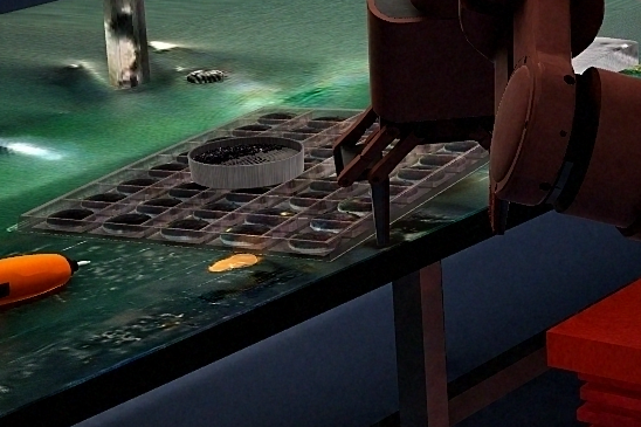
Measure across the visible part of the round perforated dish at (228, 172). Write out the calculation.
Real span ≈ 10.7 cm
Opposite edges: (189, 166), (304, 158)
Span in the image = √((304 − 189)² + (166 − 158)²) = 115 px
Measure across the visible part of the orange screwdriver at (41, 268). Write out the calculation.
Real span ≈ 3.0 cm
Opposite edges: (38, 255), (47, 291)
Span in the image = √((47 − 38)² + (291 − 255)²) = 37 px
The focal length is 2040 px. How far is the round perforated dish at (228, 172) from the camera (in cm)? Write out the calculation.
Depth = focal length × real span ÷ span in the image = 2040 × 10.7 ÷ 115 = 189.8 cm
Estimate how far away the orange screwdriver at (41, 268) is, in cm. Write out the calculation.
Depth = focal length × real span ÷ span in the image = 2040 × 3.0 ÷ 37 = 165.4 cm
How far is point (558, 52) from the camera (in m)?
0.883
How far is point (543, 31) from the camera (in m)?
0.890
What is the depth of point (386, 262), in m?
1.733
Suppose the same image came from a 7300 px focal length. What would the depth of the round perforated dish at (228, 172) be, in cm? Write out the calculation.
Depth = focal length × real span ÷ span in the image = 7300 × 10.7 ÷ 115 = 679.2 cm
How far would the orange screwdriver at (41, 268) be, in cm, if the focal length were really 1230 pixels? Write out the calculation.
Depth = focal length × real span ÷ span in the image = 1230 × 3.0 ÷ 37 = 99.7 cm
